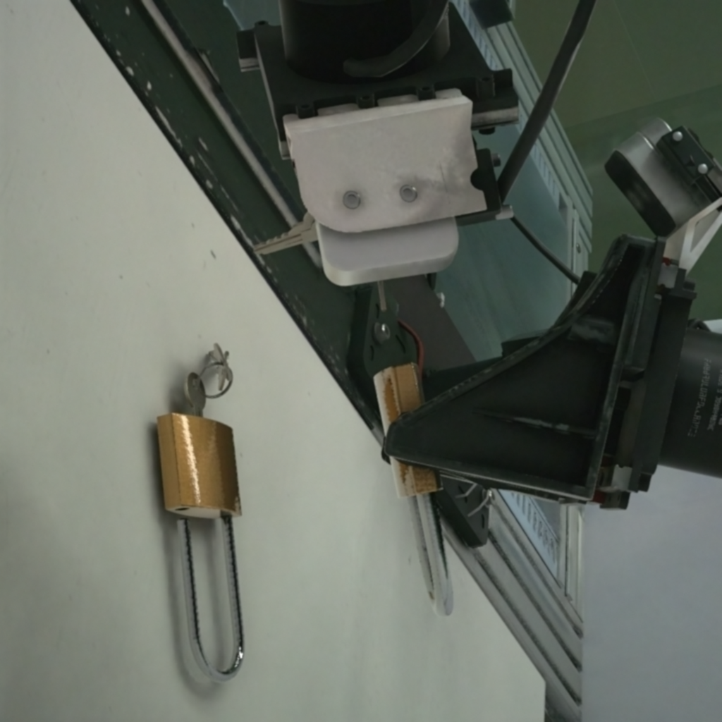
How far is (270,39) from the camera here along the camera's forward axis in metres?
0.606

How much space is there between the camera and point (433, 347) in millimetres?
1146

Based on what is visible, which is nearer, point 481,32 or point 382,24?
point 382,24

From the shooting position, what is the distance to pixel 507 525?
1.242 metres

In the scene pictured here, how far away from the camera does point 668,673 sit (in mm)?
1283

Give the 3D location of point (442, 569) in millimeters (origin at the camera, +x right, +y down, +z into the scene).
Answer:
(31, 80, 649)

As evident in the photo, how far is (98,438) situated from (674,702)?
65.8cm

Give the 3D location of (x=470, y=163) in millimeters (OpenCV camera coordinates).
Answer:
(33, -59, 512)

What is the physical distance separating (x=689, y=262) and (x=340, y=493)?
359mm

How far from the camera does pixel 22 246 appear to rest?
2.394ft

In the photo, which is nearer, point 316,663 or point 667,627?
point 316,663

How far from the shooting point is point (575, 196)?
5.263 ft

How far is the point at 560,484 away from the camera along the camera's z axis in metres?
0.622

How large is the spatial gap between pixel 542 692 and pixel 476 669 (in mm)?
128

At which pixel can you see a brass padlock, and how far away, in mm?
(438,572), 650 mm

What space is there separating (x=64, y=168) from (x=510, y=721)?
1.810ft

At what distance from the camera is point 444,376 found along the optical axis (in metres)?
1.078

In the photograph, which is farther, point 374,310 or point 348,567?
point 374,310
